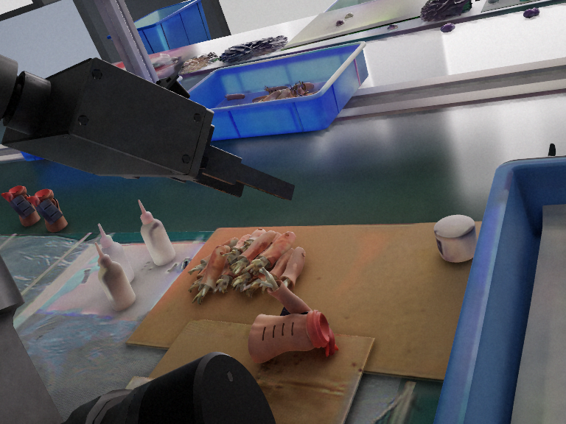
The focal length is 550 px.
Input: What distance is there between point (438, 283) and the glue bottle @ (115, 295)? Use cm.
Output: 41.2cm
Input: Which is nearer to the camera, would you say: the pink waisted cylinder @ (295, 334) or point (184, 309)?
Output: the pink waisted cylinder @ (295, 334)
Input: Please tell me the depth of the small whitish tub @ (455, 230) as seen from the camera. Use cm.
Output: 59.1cm
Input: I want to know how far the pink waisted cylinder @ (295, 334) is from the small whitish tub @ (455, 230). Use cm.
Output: 20.7cm
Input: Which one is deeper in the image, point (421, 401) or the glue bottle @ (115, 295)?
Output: the glue bottle @ (115, 295)
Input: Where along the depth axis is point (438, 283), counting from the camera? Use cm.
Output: 58.4cm
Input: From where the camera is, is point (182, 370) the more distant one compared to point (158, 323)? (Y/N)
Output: N
